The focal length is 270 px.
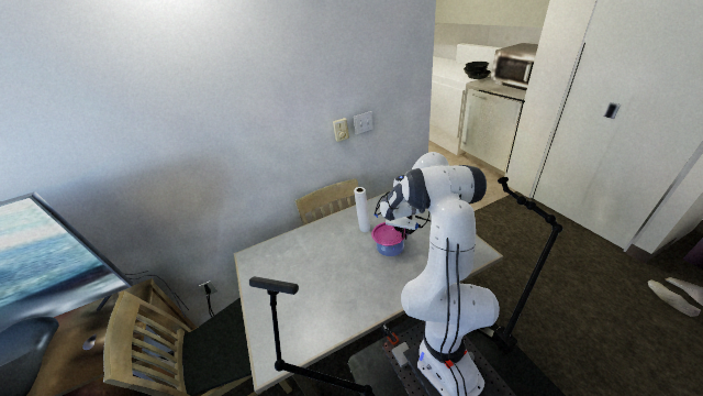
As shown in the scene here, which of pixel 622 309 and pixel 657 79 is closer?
pixel 657 79

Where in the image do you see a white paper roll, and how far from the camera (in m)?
[364, 226], 1.527 m

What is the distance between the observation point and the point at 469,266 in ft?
2.209

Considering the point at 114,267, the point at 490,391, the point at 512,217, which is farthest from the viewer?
the point at 512,217

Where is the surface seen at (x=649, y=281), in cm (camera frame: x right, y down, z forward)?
(201.0, 55.9, 183.2)

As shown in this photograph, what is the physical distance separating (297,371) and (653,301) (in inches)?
92.04

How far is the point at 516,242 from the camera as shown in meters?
2.294

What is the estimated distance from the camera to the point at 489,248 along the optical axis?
136.0 centimetres

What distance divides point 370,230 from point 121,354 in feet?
3.967

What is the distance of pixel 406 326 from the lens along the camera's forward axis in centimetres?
111.4

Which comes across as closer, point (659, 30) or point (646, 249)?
point (659, 30)

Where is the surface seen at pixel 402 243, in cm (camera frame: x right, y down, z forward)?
(26.4, 23.5, 140.4)

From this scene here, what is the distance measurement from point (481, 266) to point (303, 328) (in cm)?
85.8

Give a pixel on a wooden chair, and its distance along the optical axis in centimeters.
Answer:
[214,352], 141.9 centimeters

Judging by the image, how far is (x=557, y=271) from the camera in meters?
2.039

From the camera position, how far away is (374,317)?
1.153m

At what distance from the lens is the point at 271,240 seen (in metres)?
1.603

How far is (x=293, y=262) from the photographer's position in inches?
57.03

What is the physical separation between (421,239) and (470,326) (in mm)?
758
